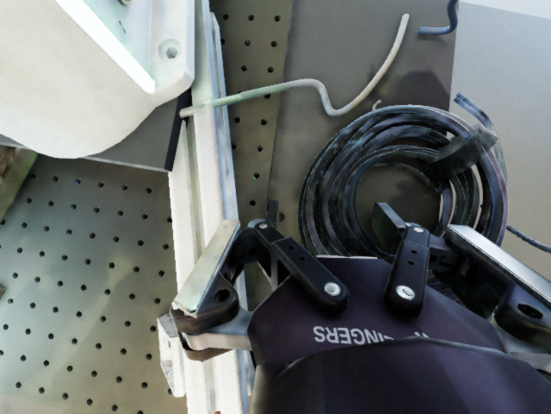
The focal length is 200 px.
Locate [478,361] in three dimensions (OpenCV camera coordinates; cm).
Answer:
(3.5, 2.7, 3.5)

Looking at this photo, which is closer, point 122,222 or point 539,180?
point 122,222

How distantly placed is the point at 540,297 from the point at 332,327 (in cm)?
7.5

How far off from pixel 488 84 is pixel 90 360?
1.654 meters

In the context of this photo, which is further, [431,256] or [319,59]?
[319,59]

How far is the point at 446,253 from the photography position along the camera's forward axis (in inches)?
4.13

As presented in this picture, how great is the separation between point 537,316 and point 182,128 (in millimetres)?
204

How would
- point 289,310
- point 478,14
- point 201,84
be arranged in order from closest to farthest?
point 289,310 → point 201,84 → point 478,14

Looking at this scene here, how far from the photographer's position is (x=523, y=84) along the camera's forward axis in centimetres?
97.7

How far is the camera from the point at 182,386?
0.453 ft

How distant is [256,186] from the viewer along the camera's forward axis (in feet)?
0.600

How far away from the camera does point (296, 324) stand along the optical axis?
67mm

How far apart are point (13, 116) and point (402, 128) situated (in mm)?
257

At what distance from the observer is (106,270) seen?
19.2 centimetres

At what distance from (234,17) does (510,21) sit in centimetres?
163.6

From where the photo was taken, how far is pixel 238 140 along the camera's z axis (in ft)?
0.613

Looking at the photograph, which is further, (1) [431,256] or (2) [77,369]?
(2) [77,369]

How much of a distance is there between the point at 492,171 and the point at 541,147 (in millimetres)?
1419

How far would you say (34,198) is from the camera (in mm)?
203

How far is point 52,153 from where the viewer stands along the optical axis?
0.468 ft

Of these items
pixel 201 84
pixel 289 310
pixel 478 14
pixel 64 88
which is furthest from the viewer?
pixel 478 14

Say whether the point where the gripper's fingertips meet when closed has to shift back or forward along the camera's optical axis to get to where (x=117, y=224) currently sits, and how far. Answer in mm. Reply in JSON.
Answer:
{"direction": "forward", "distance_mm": 24}

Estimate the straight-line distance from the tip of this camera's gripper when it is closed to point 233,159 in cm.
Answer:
9.3

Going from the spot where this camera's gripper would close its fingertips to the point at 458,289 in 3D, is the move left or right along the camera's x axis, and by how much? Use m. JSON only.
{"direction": "right", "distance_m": 0.054}

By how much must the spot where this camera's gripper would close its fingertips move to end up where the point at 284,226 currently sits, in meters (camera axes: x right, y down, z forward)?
(-0.032, 0.019, 0.023)

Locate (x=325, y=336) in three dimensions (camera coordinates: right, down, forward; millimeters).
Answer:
(16, 41, 63)

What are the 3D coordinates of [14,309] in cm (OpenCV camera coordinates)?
(-25.9, 10.1, 19.8)
